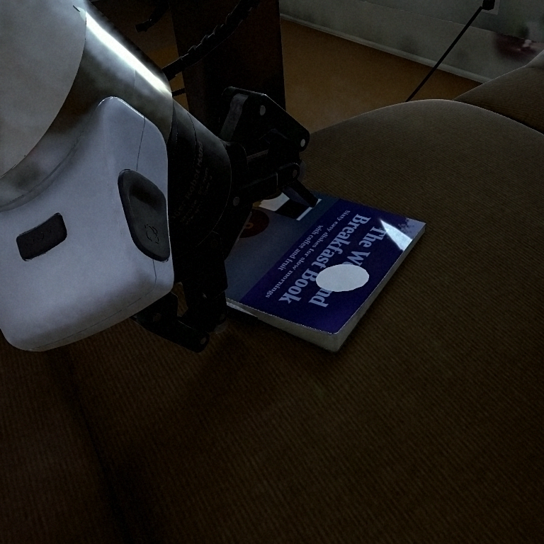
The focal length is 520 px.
Ranking pixel (333, 98) and pixel (30, 316) by distance from the camera, which comes out farther? pixel (333, 98)
Depth estimate for pixel (542, 443), please. 0.293 meters
Tell me how far into the scene pixel (514, 11) sits, measured from the camera. 1.650 meters
Checking: how far is pixel (443, 286) from my camera right now? 0.384 meters
How much distance separates the camera from pixel (171, 163)? 0.214 meters
I want to know how far pixel (159, 75) is from the camera. 0.206 meters
Between pixel (542, 443) and pixel (443, 286), how far is it? 0.127 meters
Can you estimate how far pixel (30, 316) is from pixel (171, 163)? 0.081 meters
